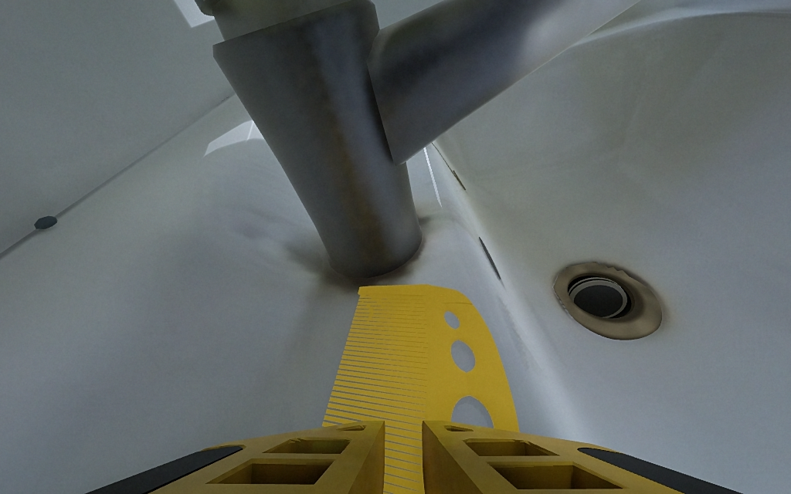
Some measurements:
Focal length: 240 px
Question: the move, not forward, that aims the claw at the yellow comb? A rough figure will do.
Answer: right by 0 inches, up by 1 inch

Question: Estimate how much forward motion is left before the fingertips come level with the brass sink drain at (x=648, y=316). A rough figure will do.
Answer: 4 inches

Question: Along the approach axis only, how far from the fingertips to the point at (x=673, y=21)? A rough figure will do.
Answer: 5 inches

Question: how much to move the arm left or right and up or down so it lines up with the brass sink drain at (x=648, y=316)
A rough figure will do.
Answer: right by 7 inches, up by 1 inch

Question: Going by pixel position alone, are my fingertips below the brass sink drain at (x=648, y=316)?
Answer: yes

